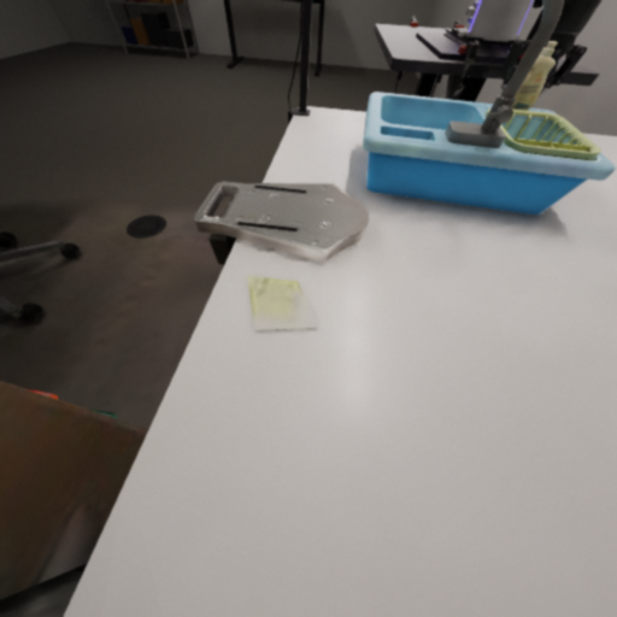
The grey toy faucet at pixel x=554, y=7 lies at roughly 279mm from the camera.
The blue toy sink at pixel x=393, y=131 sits 423mm from the camera.
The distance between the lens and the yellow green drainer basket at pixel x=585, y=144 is 393mm.
